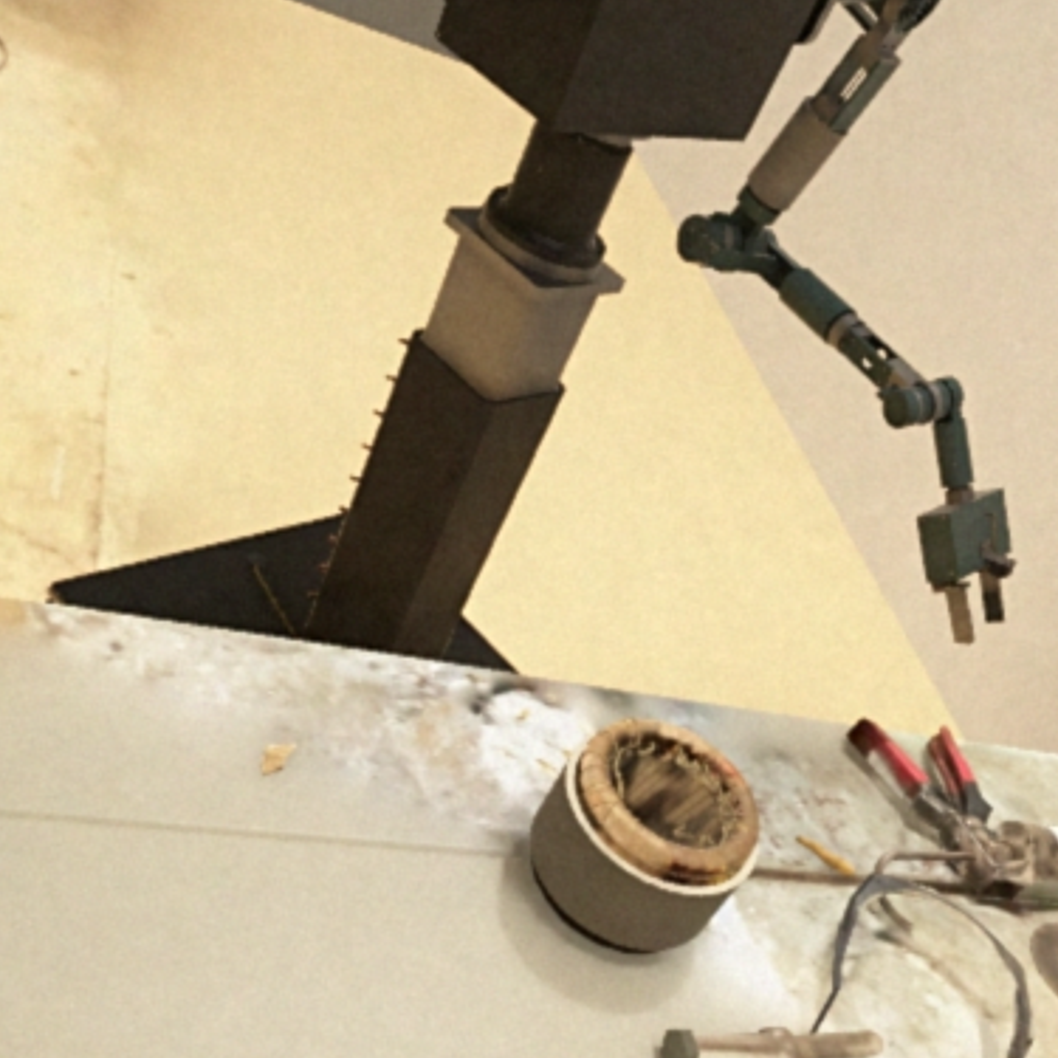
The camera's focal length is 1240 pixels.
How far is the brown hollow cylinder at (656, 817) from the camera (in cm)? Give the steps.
Real size ≈ 15.7 cm
Edges: (580, 933), (707, 742)
Apparent size = √((707 − 580)² + (933 − 742)²) = 229 px
Depth = focal length × real size ÷ apparent size = 1240 × 15.7 ÷ 229 = 85.0 cm
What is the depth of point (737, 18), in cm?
113.0
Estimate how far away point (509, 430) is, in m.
1.380
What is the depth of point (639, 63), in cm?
107.9
